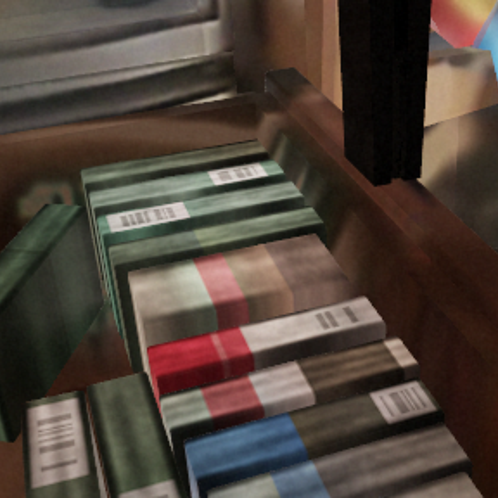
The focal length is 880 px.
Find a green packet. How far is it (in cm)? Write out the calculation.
Position in the image: (127, 467)
Edges: (98, 451), (166, 434)
Span in pixels = √((166 - 98)² + (451 - 434)²) = 70 px
Physical span ≈ 2.0 cm
Distance from the camera = focal length · physical span / span in pixels = 880 · 2.0 / 70 = 25.1 cm
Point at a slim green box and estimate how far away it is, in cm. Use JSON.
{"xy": [18, 322], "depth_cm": 33.5}
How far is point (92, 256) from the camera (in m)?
0.399
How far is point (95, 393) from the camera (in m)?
0.282
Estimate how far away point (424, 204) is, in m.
0.341
